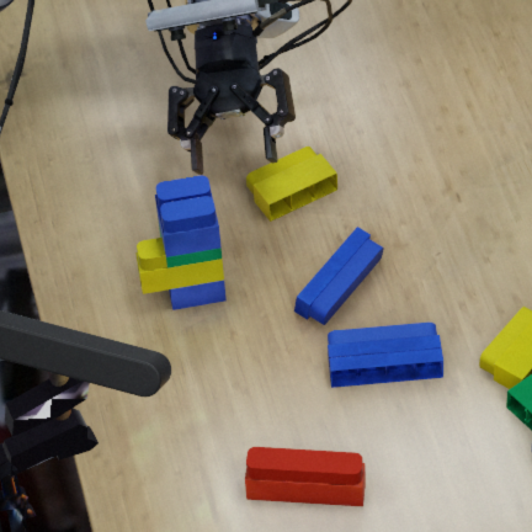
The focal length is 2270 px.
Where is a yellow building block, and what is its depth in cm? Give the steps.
Pixel: (267, 184)
Endpoints: (253, 200), (329, 164)
Span in pixels = sqrt((329 - 253)^2 + (200 - 164)^2) = 84 px
True span ≈ 10.1 cm
Distance = focal length * true span / span in pixels = 2270 * 10.1 / 84 = 272.9 cm
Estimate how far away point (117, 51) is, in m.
2.899
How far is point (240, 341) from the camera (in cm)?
259.1
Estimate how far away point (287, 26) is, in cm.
268.9
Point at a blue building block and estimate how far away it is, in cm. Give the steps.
Pixel: (181, 223)
Endpoints: (161, 230), (217, 221)
Span in pixels = sqrt((217 - 161)^2 + (230 - 221)^2) = 57 px
True span ≈ 6.4 cm
Distance = focal length * true span / span in pixels = 2270 * 6.4 / 57 = 254.9 cm
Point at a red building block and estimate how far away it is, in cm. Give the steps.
Pixel: (344, 482)
Endpoints: (246, 472), (365, 480)
Span in pixels = sqrt((365 - 246)^2 + (480 - 472)^2) = 119 px
True span ≈ 12.7 cm
Distance = focal length * true span / span in pixels = 2270 * 12.7 / 119 = 242.3 cm
